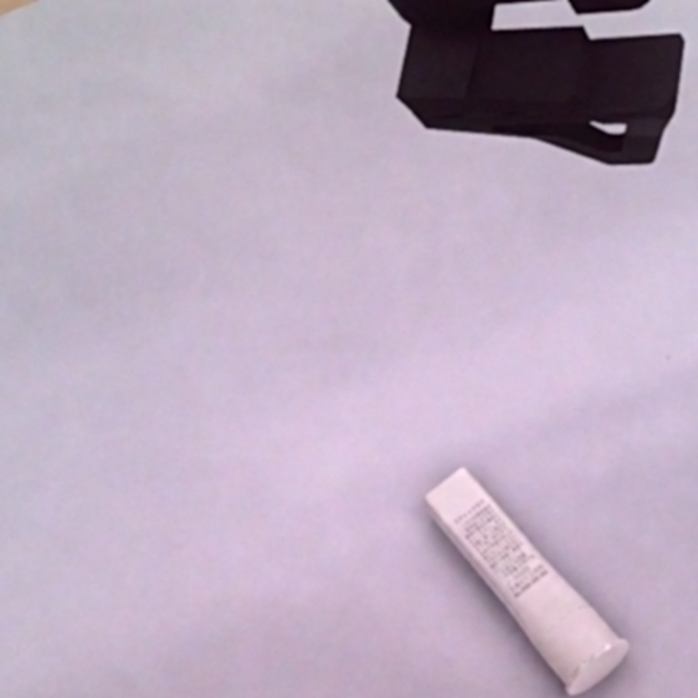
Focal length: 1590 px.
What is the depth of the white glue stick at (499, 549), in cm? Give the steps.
True span: about 6.0 cm
Edge pixels: (443, 481), (545, 605)
Span in pixels = sqrt((545 - 443)^2 + (605 - 481)^2) = 161 px
Depth = focal length * true span / span in pixels = 1590 * 6.0 / 161 = 59.3 cm
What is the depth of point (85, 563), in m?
0.607
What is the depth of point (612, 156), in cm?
44.0
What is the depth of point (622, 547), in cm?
57.6
